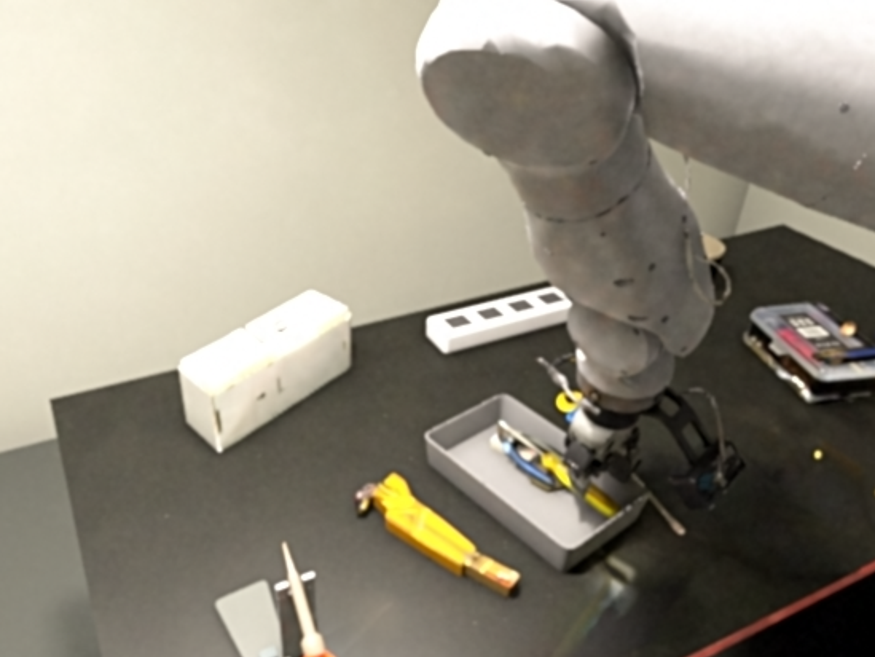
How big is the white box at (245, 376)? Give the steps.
True size ≈ 23.9 cm
Edges: (186, 415), (347, 311)
Size in pixels = √((347 − 186)² + (415 − 311)²) = 192 px
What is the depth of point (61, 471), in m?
2.00
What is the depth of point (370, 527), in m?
0.79
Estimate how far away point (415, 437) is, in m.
0.91
